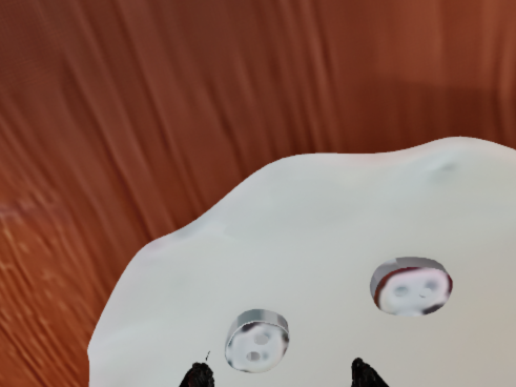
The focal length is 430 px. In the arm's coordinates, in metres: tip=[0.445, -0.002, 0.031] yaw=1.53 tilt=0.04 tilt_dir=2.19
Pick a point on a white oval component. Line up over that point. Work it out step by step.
White oval component: at (429, 281)
Spot straight below the gripper: (266, 258)
Offset right in the image ≈ 0.054 m
Offset up in the image ≈ -0.010 m
Image right, in the arm's axes = (cos(yaw), sin(yaw)) = (cos(1.53), sin(1.53)) = (0.041, 0.999)
Image up, in the arm's axes = (-sin(yaw), cos(yaw)) = (-0.999, 0.041)
Move = offset right × image right + offset up × image up = 0.054 × (0.041, 0.999) + (-0.010) × (-0.999, 0.041) = (0.012, 0.054) m
New position = tip + move = (0.445, -0.002) + (0.012, 0.054) = (0.457, 0.052) m
Length of the move = √(0.012² + 0.054²) = 0.055 m
Lined up before the move (within 0.02 m)? 0.055 ≥ 0.02, so no
